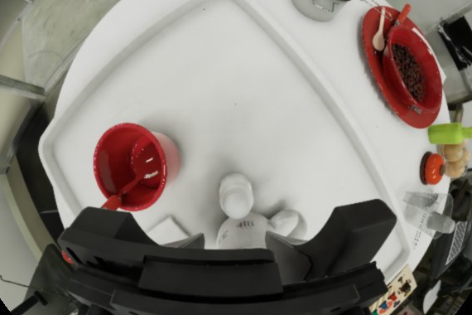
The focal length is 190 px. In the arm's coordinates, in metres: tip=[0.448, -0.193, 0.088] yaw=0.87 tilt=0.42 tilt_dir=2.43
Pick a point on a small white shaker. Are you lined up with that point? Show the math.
Small white shaker: at (238, 191)
Where the gripper would land: (234, 218)
Gap right in the picture ~ 0.006 m
Gap up in the picture ~ 0.029 m
Picture right, in the arm's axes = (cos(yaw), sin(yaw)) = (cos(0.87), sin(0.87)) = (0.645, 0.764)
Picture up, in the arm's axes = (-sin(yaw), cos(yaw)) = (-0.764, 0.645)
Move = gap right * picture right + gap up * picture up = 0.006 * (0.645, 0.764) + 0.029 * (-0.764, 0.645) = (-0.018, 0.023) m
Target = tip + move = (0.448, -0.193) + (-0.018, 0.023) = (0.430, -0.170) m
Length of the move = sqrt((-0.018)**2 + 0.023**2) = 0.029 m
Lined up (within 0.02 m)? 0.029 >= 0.02, so no
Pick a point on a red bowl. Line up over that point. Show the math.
Red bowl: at (434, 89)
Where the gripper would land: (234, 218)
Gap right in the picture ~ 0.386 m
Gap up in the picture ~ 0.162 m
Picture right, in the arm's axes = (cos(yaw), sin(yaw)) = (cos(0.87), sin(0.87)) = (0.645, 0.764)
Picture up, in the arm's axes = (-sin(yaw), cos(yaw)) = (-0.764, 0.645)
Move = gap right * picture right + gap up * picture up = 0.386 * (0.645, 0.764) + 0.162 * (-0.764, 0.645) = (0.125, 0.399) m
Target = tip + move = (0.448, -0.193) + (0.125, 0.399) = (0.573, 0.206) m
Length of the move = sqrt(0.125**2 + 0.399**2) = 0.418 m
Lined up before moving (within 0.02 m)? 0.418 >= 0.02, so no
